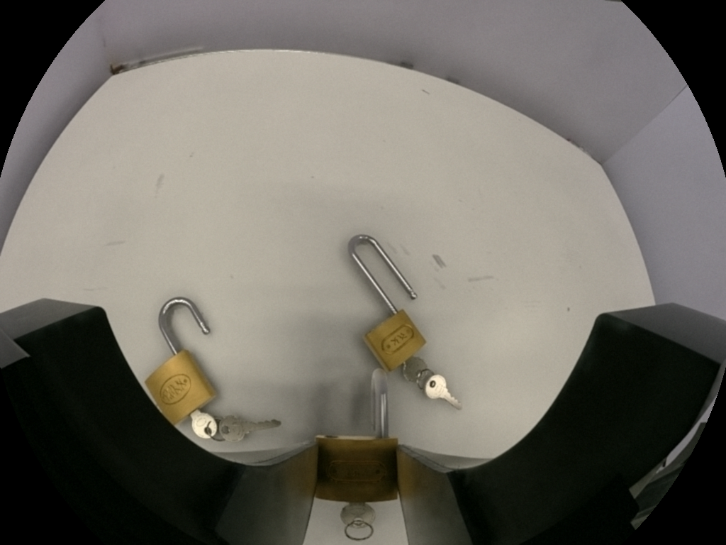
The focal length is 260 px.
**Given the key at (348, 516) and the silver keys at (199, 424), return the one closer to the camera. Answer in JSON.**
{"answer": "key"}

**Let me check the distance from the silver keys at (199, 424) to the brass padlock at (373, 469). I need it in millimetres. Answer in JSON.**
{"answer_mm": 96}

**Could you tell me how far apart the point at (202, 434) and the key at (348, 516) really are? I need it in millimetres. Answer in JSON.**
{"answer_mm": 88}

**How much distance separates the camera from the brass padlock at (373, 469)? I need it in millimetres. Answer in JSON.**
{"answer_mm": 88}

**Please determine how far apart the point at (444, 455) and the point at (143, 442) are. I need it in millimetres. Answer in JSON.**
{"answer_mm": 75}

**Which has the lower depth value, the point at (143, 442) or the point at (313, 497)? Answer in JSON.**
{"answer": "point at (143, 442)"}

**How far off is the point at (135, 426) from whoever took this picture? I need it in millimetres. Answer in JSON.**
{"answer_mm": 17}

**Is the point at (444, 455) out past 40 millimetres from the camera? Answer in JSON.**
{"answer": true}

